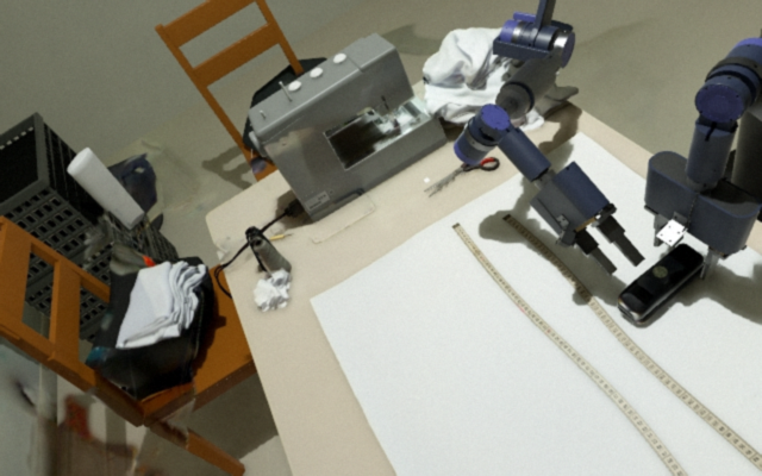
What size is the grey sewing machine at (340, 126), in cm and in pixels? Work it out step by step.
Actual size ~ 34.5 cm
Edges: (276, 165), (411, 85)
Size in pixels = sqrt((411 - 276)**2 + (165 - 85)**2) = 157 px
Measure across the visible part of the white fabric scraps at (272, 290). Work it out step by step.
Actual size ~ 8.4 cm
Edges: (252, 294), (289, 288)
Size in pixels = sqrt((289 - 252)**2 + (294 - 288)**2) = 37 px
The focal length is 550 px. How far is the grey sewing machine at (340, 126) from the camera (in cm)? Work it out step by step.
Depth = focal length * actual size / size in pixels = 550 * 34.5 / 157 = 120.9 cm
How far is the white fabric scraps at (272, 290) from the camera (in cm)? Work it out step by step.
Depth = focal length * actual size / size in pixels = 550 * 8.4 / 37 = 124.9 cm
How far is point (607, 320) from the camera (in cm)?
91.8
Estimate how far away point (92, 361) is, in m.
1.52
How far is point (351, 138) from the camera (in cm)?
134.7
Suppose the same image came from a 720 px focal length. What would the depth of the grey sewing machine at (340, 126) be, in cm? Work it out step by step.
Depth = focal length * actual size / size in pixels = 720 * 34.5 / 157 = 158.2 cm
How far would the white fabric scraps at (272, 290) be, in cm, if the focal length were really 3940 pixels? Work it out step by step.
Depth = focal length * actual size / size in pixels = 3940 * 8.4 / 37 = 894.5 cm
